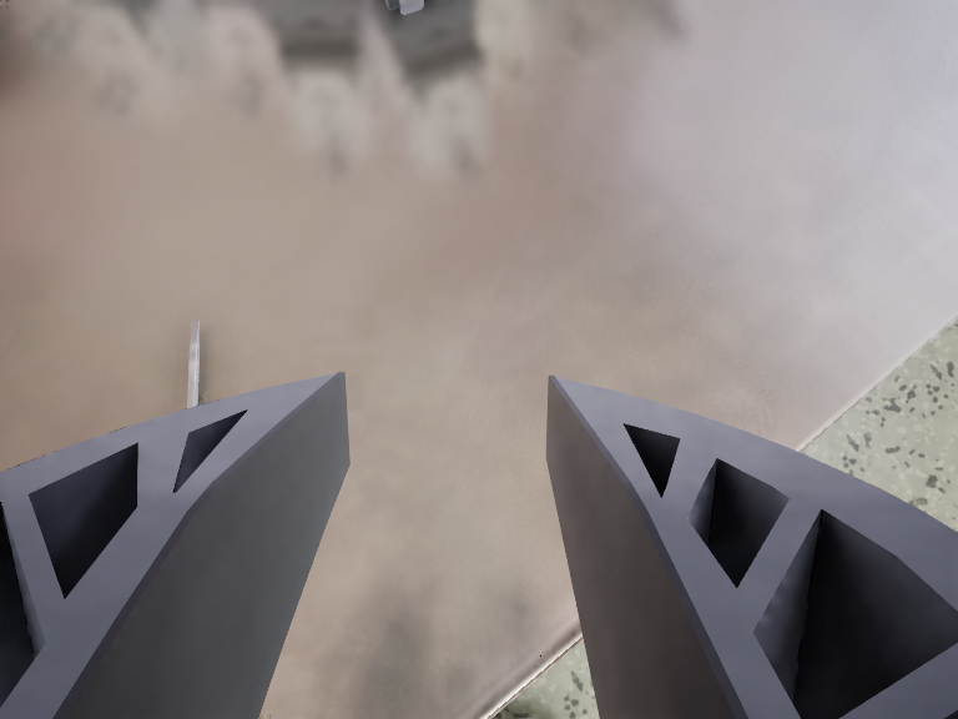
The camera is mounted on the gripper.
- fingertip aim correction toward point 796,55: 8.5 cm to the right / 2.9 cm up
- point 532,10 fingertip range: 17.3 cm
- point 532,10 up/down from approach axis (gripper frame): 3.9 cm up
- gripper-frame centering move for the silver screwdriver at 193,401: 5.9 cm to the left / 3.7 cm down
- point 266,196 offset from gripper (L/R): 4.7 cm to the left
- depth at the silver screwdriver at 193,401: 21.2 cm
